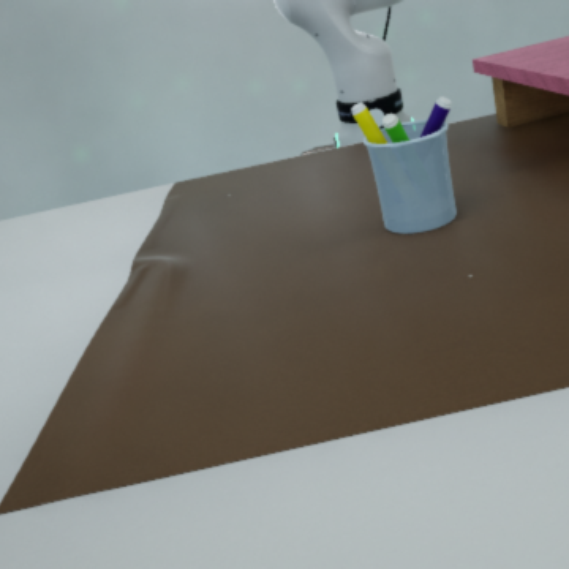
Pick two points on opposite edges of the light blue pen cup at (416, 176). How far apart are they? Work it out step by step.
Real span ≈ 8.0 cm
Edge pixels: (376, 182), (450, 171)
Span in the image = sqrt((450 - 376)^2 + (182 - 171)^2) = 75 px
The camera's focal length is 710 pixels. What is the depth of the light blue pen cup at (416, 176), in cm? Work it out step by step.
Depth = focal length * real span / span in the image = 710 * 8.0 / 75 = 75.7 cm
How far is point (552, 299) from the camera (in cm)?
57.8
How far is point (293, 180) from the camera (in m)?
1.07
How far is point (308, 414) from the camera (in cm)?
49.7
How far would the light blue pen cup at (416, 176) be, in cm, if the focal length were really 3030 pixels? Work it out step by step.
Depth = focal length * real span / span in the image = 3030 * 8.0 / 75 = 323.2 cm
